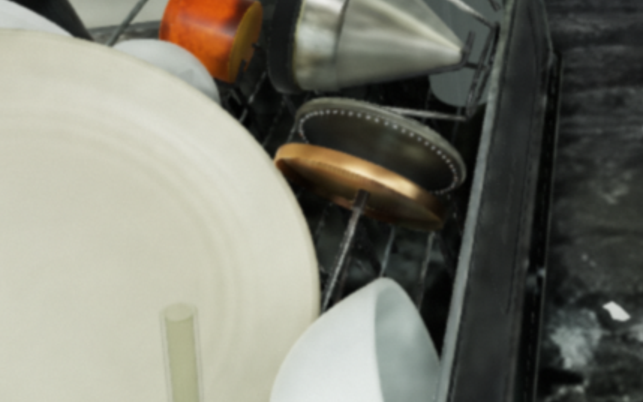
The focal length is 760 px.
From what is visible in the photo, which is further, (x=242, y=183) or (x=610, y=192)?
(x=610, y=192)

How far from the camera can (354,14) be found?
1.244 feet

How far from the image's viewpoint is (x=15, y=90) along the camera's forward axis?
1.227ft

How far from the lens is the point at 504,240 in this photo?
368 millimetres

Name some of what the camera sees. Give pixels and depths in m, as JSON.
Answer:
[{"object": "copper lid", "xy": [309, 168], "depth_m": 0.389}, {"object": "silver metal cone", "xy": [366, 14], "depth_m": 0.381}, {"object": "clear straw", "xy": [176, 333], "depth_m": 0.203}]

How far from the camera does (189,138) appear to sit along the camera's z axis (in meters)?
0.401

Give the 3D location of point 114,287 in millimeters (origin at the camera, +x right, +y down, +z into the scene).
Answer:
(-90, 37, 349)

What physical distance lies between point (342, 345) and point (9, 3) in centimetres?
26.9

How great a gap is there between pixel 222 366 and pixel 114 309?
5.3cm

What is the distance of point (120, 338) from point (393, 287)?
119 millimetres

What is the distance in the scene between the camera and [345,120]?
374 mm

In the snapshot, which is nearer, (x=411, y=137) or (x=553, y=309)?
(x=411, y=137)

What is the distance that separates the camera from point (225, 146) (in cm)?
39.9

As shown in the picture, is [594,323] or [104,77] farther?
[594,323]

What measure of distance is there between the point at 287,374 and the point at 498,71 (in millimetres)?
181

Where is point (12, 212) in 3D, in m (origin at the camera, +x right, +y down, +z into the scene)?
(-0.132, 0.004, 0.347)

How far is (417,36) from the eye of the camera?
389 mm

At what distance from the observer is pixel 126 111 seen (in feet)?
1.298
